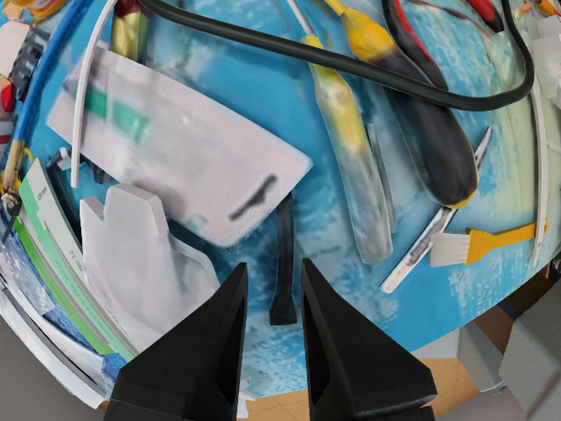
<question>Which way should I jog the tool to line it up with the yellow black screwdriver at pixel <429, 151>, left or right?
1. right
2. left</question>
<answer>1. right</answer>
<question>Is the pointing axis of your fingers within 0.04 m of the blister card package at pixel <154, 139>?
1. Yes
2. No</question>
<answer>2. No</answer>
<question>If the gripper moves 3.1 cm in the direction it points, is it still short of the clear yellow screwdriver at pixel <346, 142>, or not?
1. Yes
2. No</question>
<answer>2. No</answer>
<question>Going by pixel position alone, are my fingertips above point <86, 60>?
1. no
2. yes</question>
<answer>1. no</answer>
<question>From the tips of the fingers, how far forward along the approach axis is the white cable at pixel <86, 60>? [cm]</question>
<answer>2.2 cm</answer>
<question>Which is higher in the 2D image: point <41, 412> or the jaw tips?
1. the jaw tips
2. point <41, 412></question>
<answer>1. the jaw tips</answer>
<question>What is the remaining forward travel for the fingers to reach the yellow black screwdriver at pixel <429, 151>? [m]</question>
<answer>0.006 m</answer>
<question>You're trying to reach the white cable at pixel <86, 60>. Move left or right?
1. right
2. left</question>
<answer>2. left</answer>
